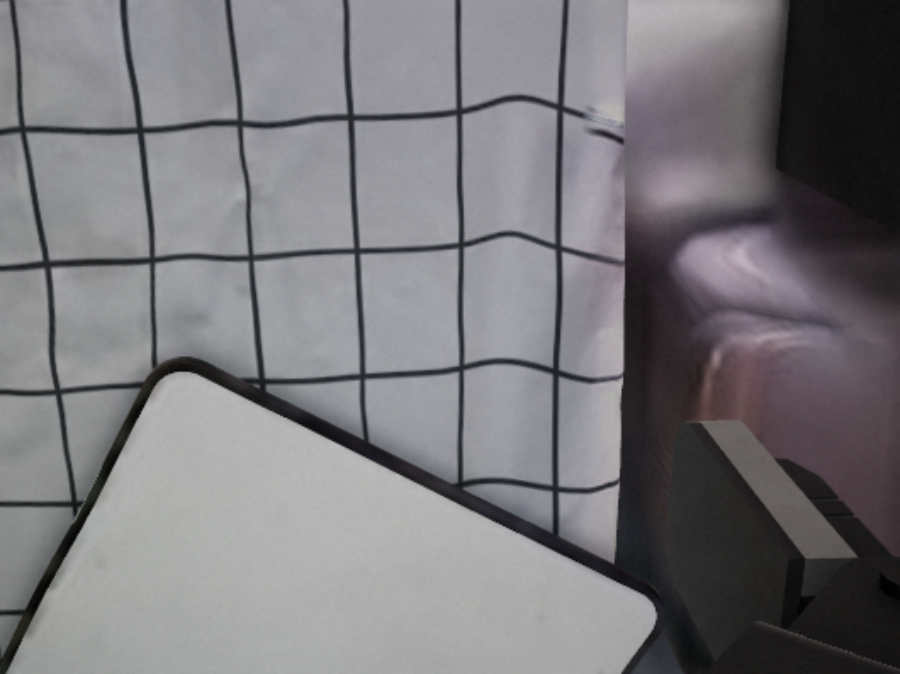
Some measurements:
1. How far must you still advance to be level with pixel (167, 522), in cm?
approx. 26.9 centimetres
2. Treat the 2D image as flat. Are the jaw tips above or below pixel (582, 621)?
above
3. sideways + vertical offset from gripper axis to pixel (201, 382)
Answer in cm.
4.9 centimetres left, 8.8 centimetres down
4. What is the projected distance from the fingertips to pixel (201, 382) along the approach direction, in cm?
approx. 26.9 centimetres
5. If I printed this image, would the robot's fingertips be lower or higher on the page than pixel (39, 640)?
higher
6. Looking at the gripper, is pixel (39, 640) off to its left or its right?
left
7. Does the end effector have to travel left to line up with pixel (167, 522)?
yep
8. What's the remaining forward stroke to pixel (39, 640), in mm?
approx. 270 millimetres
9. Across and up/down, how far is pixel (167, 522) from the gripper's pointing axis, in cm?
6.4 centimetres left, 14.5 centimetres down
